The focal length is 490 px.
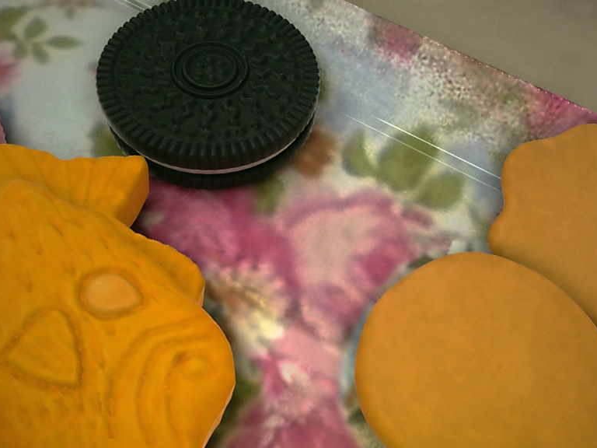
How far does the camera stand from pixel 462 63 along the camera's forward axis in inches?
4.36

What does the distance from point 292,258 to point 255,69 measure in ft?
0.132

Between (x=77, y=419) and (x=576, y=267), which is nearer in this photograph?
(x=77, y=419)

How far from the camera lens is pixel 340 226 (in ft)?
0.331

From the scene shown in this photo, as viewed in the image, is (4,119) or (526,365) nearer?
(526,365)

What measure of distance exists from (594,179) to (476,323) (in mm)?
41

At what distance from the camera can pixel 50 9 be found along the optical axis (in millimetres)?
125

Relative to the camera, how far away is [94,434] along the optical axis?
5.7cm

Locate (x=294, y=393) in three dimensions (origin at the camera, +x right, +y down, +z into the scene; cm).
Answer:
(-0.1, 2.8, 8.2)

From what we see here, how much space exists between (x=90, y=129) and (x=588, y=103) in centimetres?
12.9

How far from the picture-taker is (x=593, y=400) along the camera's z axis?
0.252 ft

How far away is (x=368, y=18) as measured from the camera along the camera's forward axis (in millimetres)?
115

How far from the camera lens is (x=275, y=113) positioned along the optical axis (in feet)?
0.323

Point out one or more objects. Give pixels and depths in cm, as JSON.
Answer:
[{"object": "orange fish cookie", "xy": [54, 250], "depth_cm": 6.9}, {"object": "black round cookie", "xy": [161, 92], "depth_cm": 9.9}]

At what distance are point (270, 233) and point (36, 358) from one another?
4.9 centimetres

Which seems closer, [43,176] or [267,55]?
[43,176]

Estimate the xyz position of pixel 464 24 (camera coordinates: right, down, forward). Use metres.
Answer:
(0.050, -0.060, 0.149)

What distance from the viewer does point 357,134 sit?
0.377 feet
